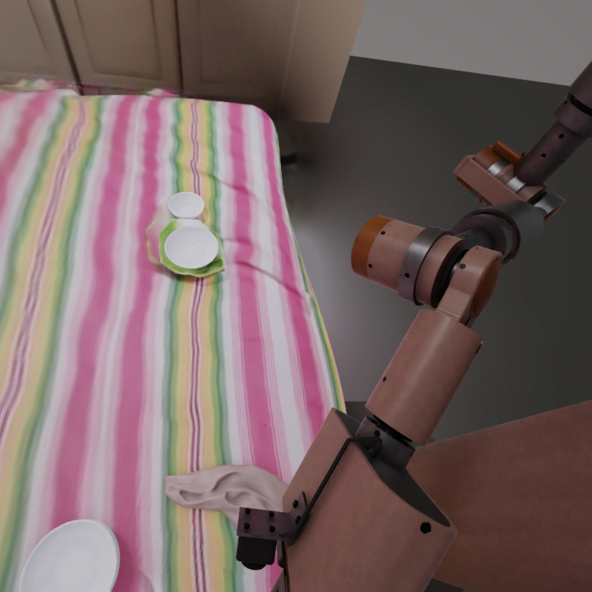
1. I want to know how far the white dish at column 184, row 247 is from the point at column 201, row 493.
About 329 mm, straight-line.
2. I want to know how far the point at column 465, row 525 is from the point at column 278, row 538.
About 270 mm, straight-line.
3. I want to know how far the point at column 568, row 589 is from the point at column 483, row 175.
About 427 mm, straight-line.
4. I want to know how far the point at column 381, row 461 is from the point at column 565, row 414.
About 214 mm, straight-line.
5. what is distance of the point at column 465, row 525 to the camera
About 402 mm from the camera.
